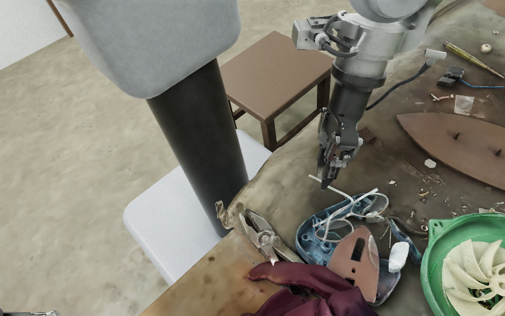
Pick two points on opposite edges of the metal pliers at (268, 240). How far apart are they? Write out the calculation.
Physical size ≈ 3.9 cm
Endpoints: (257, 250), (275, 235)
Size in pixels = √((275 - 257)² + (250 - 235)²) = 23 px
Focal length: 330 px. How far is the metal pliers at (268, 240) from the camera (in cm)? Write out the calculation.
Distance from the camera = focal length × physical size / size in pixels = 330 × 3.9 / 23 = 56.0 cm
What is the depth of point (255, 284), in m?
0.528
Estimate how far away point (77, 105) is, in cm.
176.0
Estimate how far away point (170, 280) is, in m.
0.850
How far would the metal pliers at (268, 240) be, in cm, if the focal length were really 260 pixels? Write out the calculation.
Distance from the camera = focal length × physical size / size in pixels = 260 × 3.9 / 23 = 44.1 cm
